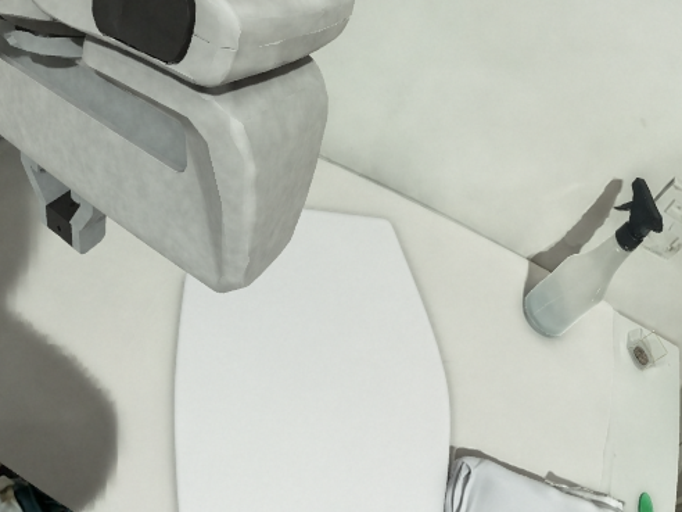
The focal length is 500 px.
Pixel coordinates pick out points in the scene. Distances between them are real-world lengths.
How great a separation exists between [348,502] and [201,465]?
0.15 meters

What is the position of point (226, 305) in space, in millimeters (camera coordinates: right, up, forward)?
(-130, -55, 551)

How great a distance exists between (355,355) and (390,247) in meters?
0.17

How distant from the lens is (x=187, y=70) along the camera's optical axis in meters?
0.10

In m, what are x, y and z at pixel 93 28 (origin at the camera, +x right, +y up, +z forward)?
(-0.061, 0.056, 0.103)

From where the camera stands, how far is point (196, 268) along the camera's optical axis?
0.515ft

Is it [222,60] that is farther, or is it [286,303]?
[286,303]

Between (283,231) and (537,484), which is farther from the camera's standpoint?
(537,484)

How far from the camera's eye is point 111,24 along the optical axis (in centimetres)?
10.0

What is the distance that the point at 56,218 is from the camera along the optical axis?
20.0 cm

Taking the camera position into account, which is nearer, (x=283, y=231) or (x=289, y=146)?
(x=289, y=146)

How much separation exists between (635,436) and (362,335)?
1.377ft

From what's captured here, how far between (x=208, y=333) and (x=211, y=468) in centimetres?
14.7

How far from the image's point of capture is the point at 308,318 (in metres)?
0.57

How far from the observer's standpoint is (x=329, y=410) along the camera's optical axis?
20.08 inches

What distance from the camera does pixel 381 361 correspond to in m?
0.56

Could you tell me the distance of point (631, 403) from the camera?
2.002ft

